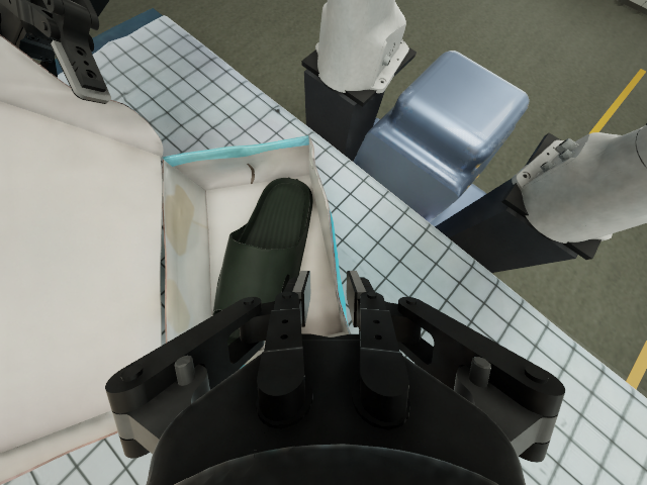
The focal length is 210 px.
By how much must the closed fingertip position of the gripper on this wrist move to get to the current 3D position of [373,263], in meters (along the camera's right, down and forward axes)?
(0.080, 0.003, 0.207)

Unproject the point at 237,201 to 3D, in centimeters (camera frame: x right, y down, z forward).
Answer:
(-14.9, -7.0, 36.9)

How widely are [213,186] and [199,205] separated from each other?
0.04m

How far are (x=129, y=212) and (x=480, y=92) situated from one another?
2.053 ft

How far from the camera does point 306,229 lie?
349 millimetres

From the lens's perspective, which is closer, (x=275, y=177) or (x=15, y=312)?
(x=15, y=312)

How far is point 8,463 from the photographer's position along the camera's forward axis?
130 millimetres

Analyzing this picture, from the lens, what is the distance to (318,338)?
83 mm

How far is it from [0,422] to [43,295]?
84 mm

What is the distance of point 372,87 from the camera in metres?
0.45

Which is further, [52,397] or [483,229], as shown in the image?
[483,229]

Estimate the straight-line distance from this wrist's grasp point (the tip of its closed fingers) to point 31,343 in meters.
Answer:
0.23

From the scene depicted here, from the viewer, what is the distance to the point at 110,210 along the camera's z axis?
0.22 m

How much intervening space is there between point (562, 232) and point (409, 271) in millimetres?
271

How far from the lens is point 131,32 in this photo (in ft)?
1.57

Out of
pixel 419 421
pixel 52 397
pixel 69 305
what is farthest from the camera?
pixel 69 305

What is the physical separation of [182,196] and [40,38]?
0.17 m

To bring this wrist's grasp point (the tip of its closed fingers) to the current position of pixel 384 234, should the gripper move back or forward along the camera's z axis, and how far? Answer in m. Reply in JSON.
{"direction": "forward", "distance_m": 0.220}

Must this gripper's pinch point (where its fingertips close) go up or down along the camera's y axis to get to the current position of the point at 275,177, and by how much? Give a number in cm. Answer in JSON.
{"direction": "up", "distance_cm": 14.6}

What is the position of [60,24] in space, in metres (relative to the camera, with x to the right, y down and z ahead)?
(-0.194, -0.160, 0.158)

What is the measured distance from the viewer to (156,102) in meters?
0.43

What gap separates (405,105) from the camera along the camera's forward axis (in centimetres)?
43.5

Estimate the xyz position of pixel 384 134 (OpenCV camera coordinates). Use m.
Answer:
(0.140, -0.246, 0.490)

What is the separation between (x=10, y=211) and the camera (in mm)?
174

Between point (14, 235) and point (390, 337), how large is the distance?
0.29m

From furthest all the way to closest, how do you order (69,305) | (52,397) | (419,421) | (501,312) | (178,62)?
1. (178,62)
2. (501,312)
3. (69,305)
4. (52,397)
5. (419,421)

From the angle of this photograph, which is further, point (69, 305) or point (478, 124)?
point (478, 124)
